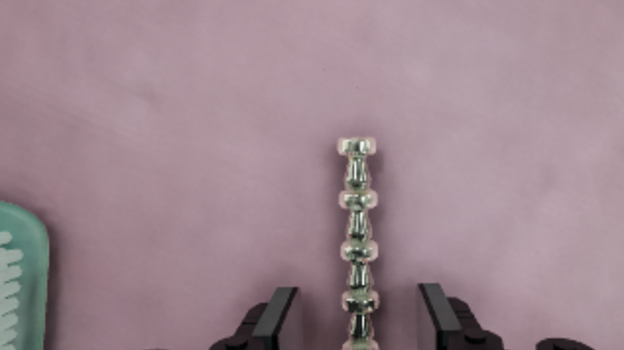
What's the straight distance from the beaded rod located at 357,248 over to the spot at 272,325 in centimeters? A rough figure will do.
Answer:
4 cm.
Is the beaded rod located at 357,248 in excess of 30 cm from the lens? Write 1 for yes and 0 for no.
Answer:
0
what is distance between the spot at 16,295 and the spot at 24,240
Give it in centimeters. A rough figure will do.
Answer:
2 cm.
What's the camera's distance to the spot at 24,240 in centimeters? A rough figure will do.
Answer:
16 cm.
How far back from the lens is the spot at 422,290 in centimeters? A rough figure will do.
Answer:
14 cm.
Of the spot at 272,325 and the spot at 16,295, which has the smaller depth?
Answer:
The spot at 272,325.
